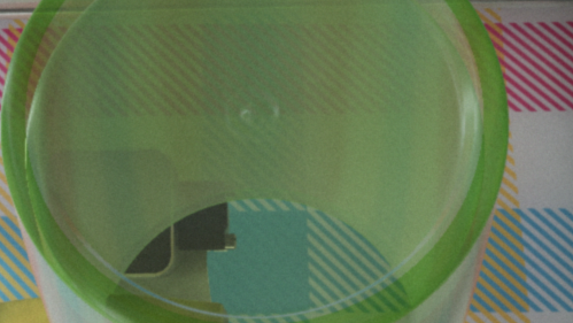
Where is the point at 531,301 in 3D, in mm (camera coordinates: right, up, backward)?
(195, -112, -804)

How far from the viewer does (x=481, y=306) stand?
803 millimetres

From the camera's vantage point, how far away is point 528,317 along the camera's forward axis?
80.0 centimetres

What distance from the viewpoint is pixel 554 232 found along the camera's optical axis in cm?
82.5

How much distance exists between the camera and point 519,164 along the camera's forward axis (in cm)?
84.7

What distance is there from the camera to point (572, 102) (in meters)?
0.867

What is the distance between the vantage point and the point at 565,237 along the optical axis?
82.4 centimetres

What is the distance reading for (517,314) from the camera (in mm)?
801

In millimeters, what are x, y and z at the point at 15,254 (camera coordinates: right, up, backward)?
(-223, -77, -824)

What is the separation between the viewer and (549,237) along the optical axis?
824 millimetres

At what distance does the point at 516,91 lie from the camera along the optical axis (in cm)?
87.1

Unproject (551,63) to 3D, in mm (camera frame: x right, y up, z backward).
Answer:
(230, 84, -880)
